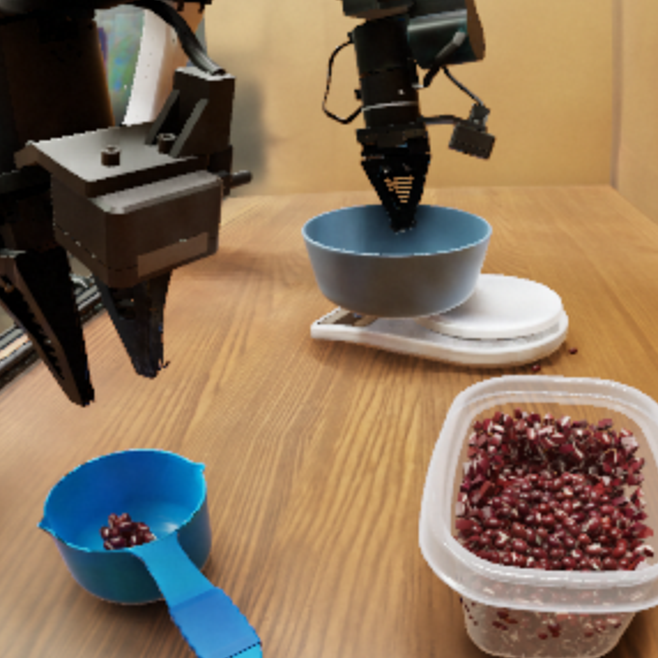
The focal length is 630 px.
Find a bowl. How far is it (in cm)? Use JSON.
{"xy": [435, 247], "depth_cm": 61.5}
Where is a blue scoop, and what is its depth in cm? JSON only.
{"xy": [136, 576], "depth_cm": 26.1}
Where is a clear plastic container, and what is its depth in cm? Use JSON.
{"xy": [587, 399], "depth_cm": 32.6}
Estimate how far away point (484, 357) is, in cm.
49.4
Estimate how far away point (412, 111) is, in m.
0.585
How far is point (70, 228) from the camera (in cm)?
17.2
